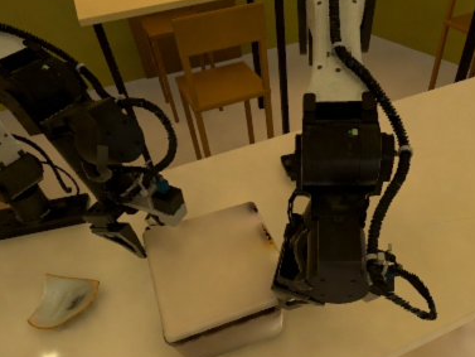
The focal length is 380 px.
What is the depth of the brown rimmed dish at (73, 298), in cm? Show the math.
Physical size ≈ 9.1 cm
Edge pixels: (54, 327), (72, 277)
Size in pixels = sqrt((72 - 54)^2 + (327 - 277)^2) = 53 px
Distance from the camera = focal length * physical size / size in pixels = 380 * 9.1 / 53 = 65.2 cm
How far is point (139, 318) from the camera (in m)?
0.616
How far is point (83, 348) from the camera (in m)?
0.585
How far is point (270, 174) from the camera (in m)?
0.856
